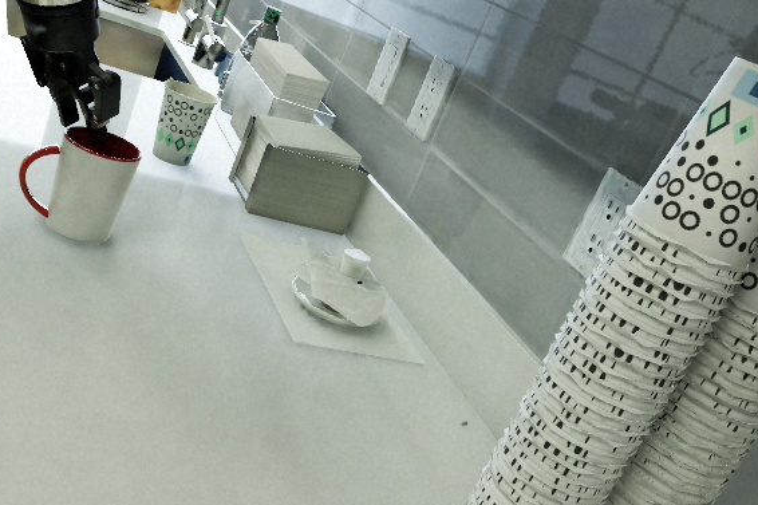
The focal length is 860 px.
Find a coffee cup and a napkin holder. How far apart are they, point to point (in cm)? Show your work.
Coffee cup: at (188, 129), depth ≈ 132.5 cm
Napkin holder: at (291, 181), depth ≈ 128.7 cm
Difference in the image plane ≈ 18.4 cm
Depth difference = 132.5 - 128.7 = 3.8 cm
Total distance = √(difference in the image plane² + depth difference²) = √(18.4² + 3.8²) = 18.8 cm
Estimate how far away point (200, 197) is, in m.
1.270
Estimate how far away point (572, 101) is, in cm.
96.7
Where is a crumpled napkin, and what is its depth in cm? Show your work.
Location: (322, 269)
Opposite edges: (308, 262), (382, 310)
Apparent size = √((382 - 308)² + (310 - 262)²) = 88 px
True size ≈ 10.8 cm
Distance from the camera = focal length × true size / apparent size = 860 × 10.8 / 88 = 105.5 cm
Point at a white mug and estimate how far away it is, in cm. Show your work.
Location: (90, 217)
Opposite edges: (24, 159), (124, 200)
Apparent size = √((124 - 24)² + (200 - 159)²) = 108 px
True size ≈ 11.5 cm
Distance from the camera = focal length × true size / apparent size = 860 × 11.5 / 108 = 91.6 cm
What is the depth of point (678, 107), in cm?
82.9
